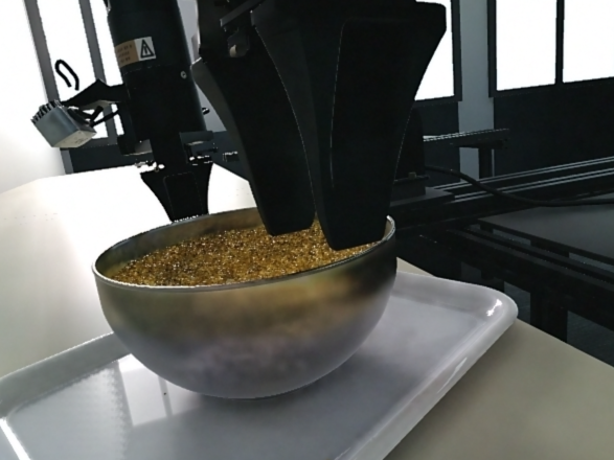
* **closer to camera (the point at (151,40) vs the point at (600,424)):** the point at (600,424)
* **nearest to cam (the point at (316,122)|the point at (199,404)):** the point at (316,122)
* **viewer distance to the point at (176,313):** 0.16 meters
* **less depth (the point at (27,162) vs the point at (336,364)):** the point at (336,364)
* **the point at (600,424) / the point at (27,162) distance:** 2.12 meters
